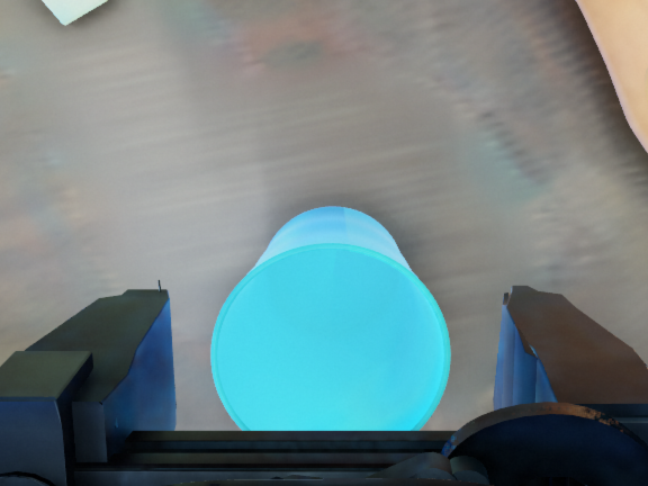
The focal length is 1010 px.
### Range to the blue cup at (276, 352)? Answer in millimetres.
From the lens, the blue cup at (276, 352) is about 216 millimetres away.

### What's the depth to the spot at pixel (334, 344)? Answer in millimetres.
In camera coordinates, the spot at pixel (334, 344) has a depth of 231 millimetres.

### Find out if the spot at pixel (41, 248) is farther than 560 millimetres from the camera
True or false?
False.

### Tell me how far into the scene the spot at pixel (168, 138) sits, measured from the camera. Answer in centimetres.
The estimated depth of the spot at pixel (168, 138) from the camera is 22.7 centimetres.

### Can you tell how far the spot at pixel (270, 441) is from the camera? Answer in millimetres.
The spot at pixel (270, 441) lies at roughly 131 millimetres from the camera.

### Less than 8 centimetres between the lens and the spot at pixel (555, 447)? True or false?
False.

